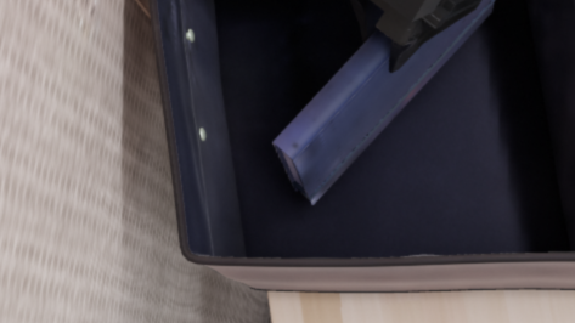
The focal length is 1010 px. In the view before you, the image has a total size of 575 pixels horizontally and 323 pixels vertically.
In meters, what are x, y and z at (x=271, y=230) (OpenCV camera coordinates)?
(-0.013, 0.058, 0.850)

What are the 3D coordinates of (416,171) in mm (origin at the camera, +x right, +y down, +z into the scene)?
(105, 9, 842)

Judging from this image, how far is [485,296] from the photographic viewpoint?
2.717 feet

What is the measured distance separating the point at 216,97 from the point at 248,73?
0.046 m

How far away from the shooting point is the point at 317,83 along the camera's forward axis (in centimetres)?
87.2

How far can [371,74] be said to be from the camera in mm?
688

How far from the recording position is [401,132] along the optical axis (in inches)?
33.53

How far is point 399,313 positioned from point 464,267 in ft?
0.542

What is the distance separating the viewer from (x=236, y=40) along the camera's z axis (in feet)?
2.929

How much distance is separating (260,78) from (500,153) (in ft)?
0.692

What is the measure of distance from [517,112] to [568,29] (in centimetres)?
10.9

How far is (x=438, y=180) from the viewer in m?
0.838

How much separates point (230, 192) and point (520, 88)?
25.1 cm

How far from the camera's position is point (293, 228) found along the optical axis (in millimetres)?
848

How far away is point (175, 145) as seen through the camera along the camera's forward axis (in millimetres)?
688

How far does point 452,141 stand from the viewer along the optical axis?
84.3 cm

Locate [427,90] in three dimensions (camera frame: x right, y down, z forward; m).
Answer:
(0.115, -0.059, 0.856)
